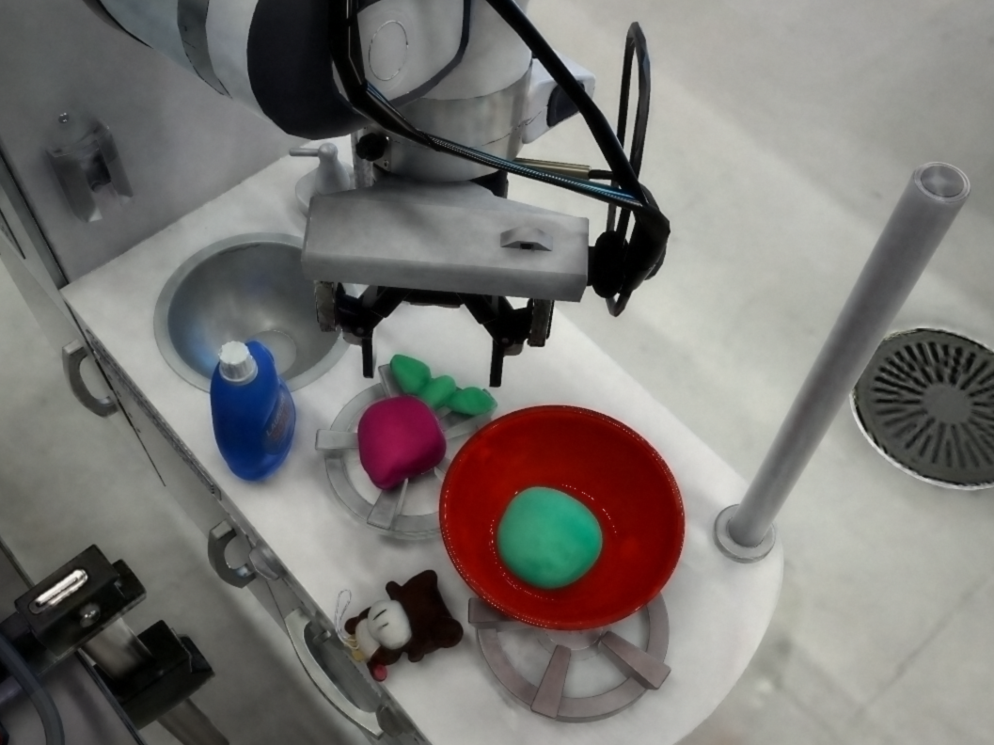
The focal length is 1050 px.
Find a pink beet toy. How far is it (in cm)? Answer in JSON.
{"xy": [393, 426], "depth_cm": 73.3}
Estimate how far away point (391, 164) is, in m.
0.52
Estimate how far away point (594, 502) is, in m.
0.74
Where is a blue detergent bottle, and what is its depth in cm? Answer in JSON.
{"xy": [255, 434], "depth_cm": 71.9}
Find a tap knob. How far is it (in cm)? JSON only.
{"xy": [329, 165], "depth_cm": 85.8}
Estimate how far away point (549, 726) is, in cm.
68.8
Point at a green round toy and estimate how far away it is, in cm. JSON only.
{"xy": [540, 535], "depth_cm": 66.3}
